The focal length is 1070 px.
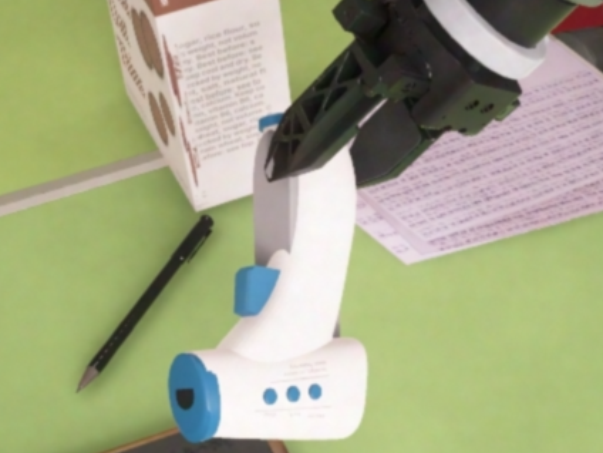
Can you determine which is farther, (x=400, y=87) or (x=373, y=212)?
(x=373, y=212)

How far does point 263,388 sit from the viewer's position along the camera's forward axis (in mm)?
421

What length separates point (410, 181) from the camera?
0.666m

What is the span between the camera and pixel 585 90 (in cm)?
73.7

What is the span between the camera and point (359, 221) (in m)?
0.643

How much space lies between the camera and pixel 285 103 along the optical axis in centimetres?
63.4

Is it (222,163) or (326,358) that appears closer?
(326,358)

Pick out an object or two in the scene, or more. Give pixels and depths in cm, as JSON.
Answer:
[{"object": "black pen", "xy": [100, 362], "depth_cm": 55.3}]

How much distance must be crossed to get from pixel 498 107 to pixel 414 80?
1.67 inches

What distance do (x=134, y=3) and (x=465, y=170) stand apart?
0.225 m

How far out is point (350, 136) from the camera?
1.413 feet

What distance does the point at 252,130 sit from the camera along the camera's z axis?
0.636 m

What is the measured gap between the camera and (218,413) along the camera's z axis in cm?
40.7

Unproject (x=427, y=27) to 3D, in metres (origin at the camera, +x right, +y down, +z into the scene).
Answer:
(0.047, -0.074, 0.404)

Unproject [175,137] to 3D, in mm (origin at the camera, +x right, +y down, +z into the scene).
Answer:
(-74, -52, 633)

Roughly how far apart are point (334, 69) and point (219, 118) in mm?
206

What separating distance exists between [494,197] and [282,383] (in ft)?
0.885

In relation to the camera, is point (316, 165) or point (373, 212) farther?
point (373, 212)
